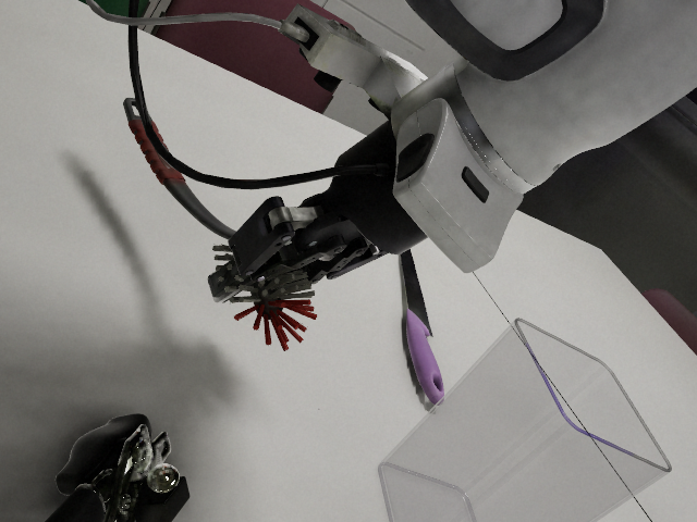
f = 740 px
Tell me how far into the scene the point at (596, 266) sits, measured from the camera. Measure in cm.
159.2 centimetres
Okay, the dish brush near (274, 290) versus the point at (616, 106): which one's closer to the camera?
The point at (616, 106)
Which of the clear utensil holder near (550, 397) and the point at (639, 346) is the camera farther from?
The point at (639, 346)
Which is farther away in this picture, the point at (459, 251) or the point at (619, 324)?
The point at (619, 324)
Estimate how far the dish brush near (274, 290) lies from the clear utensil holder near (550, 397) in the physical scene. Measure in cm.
19.9 centimetres
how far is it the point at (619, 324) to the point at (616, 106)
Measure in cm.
106.4 centimetres
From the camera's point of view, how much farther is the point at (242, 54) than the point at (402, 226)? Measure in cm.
120.5 centimetres
